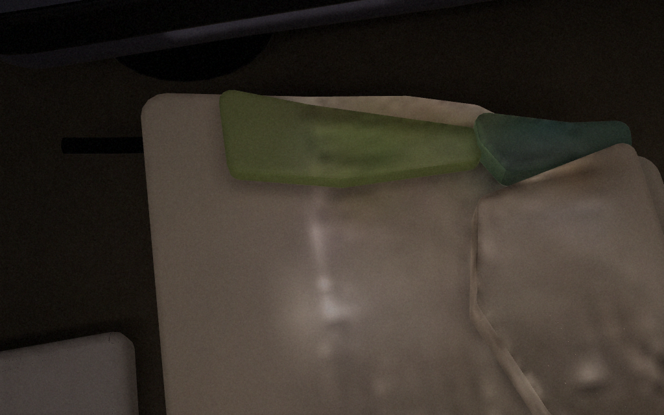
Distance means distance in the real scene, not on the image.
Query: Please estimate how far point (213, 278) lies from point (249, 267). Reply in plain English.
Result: The 3D distance between point (213, 278) and point (249, 267) comes to 0.7 inches.
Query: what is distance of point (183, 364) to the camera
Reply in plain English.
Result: The distance from the camera to point (183, 364) is 12.7 inches.
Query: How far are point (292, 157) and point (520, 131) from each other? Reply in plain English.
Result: Between point (292, 157) and point (520, 131), the distance is 4.2 inches.
